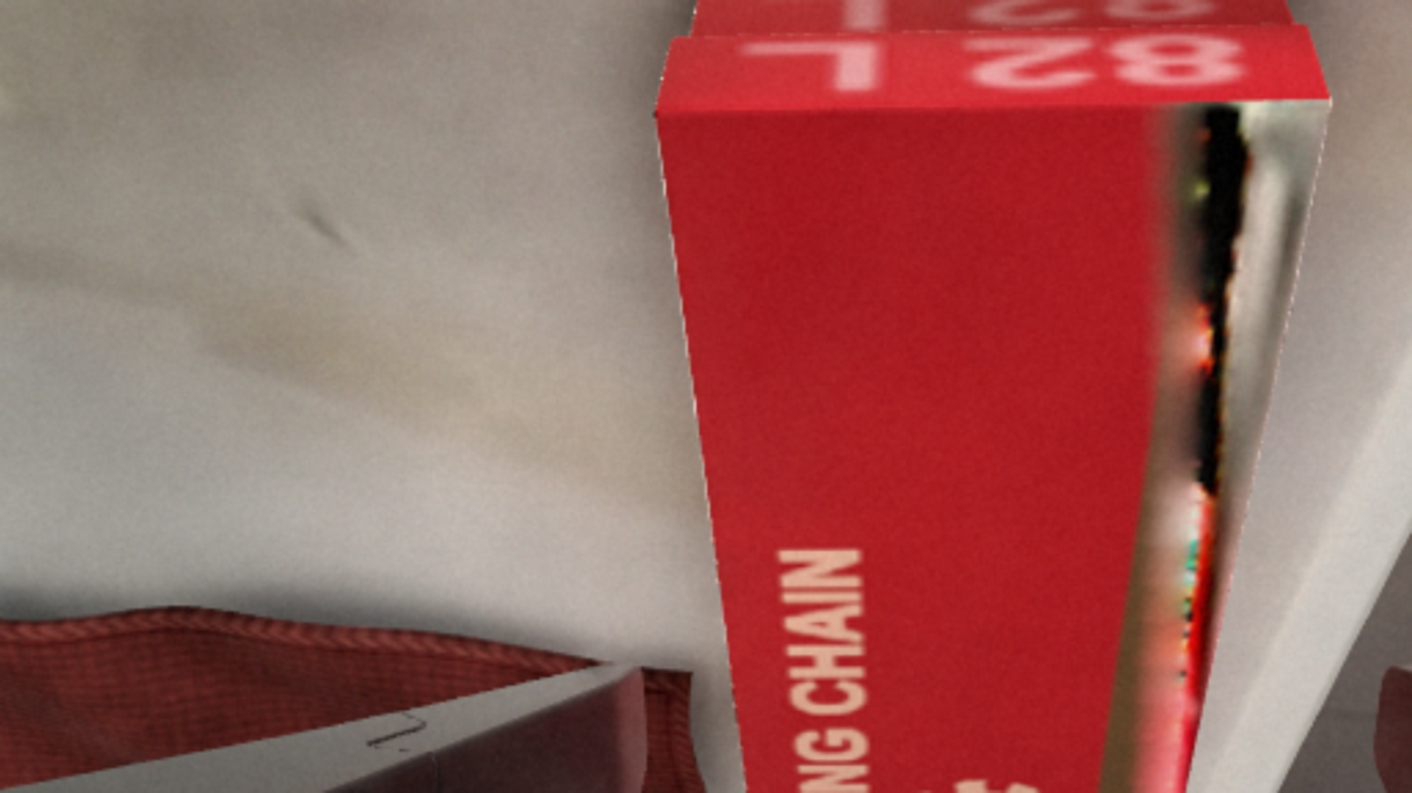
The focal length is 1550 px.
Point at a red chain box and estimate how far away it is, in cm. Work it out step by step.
Pixel: (1047, 585)
Edge pixels: (704, 487), (1254, 475)
Size in the image = sqrt((1254 - 704)^2 + (487 - 475)^2) = 550 px
Real size: about 5.8 cm
Distance from the camera = focal length * real size / size in the image = 1550 * 5.8 / 550 = 16.3 cm
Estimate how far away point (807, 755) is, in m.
0.198
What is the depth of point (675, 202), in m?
0.140
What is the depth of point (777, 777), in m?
0.201
